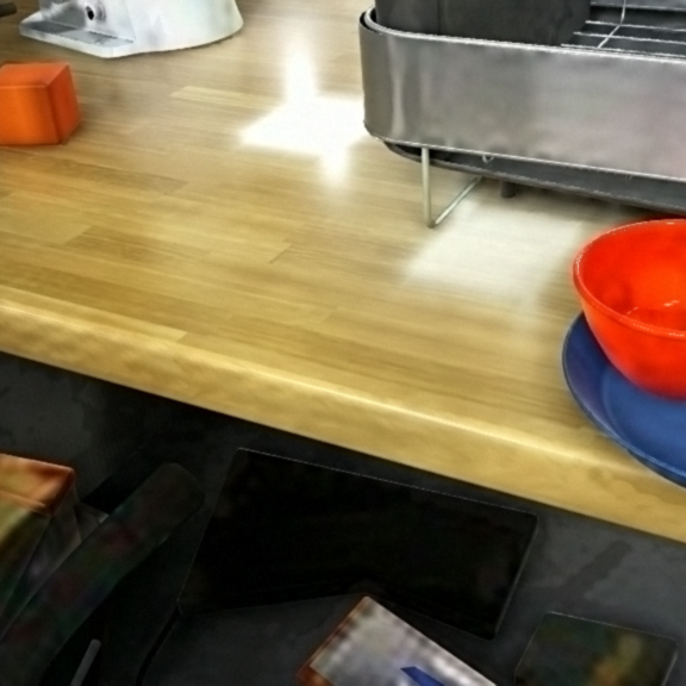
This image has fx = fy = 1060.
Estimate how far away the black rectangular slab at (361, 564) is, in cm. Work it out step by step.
True size ~ 37.6 cm
Edge pixels: (204, 529), (510, 598)
Size in the image = sqrt((510 - 204)**2 + (598 - 529)**2) = 314 px
Depth = focal length * true size / size in the image = 1060 * 37.6 / 314 = 126.9 cm
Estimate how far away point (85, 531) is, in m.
1.222
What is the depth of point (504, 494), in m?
1.351
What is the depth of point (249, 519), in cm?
128.7
